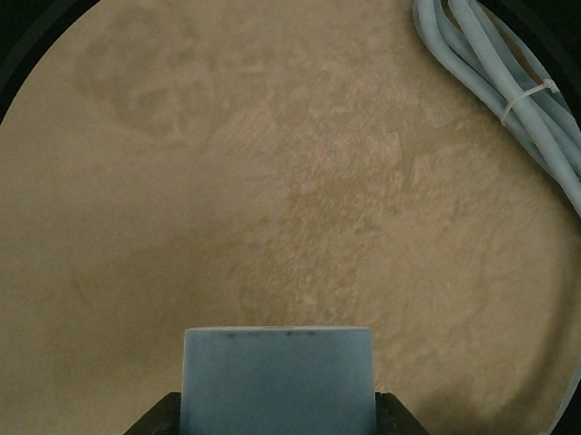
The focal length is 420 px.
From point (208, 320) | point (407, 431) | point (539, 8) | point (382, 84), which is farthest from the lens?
point (382, 84)

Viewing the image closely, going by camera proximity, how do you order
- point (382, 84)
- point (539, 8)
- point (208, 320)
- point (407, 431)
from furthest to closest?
point (382, 84)
point (208, 320)
point (407, 431)
point (539, 8)

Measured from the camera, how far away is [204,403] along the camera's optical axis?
8.6 centimetres

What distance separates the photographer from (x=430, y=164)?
20.4 cm

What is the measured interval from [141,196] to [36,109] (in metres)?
0.07

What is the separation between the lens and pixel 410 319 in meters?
0.18

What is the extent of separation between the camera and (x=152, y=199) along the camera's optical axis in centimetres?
19.5

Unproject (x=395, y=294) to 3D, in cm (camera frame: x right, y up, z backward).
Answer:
(4.7, -3.4, -18.8)

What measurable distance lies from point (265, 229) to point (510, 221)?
115 mm

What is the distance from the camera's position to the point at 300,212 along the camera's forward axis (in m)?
0.20

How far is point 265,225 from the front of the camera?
19.4cm

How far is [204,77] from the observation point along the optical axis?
212 mm

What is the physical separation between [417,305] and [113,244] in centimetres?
13.8

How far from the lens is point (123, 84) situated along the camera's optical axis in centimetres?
20.9

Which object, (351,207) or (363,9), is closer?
(351,207)

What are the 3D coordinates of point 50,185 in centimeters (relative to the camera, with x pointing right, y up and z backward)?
(-11.0, 1.5, -19.5)

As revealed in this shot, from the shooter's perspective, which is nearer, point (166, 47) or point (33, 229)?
point (33, 229)

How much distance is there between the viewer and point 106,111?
0.20 m

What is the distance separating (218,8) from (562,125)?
17.9 cm

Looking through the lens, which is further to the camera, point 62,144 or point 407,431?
point 62,144

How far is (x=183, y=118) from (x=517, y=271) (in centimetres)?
17.3

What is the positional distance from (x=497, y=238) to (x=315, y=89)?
113 mm

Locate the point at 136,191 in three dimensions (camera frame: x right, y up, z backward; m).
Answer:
(-0.071, 0.012, -0.196)
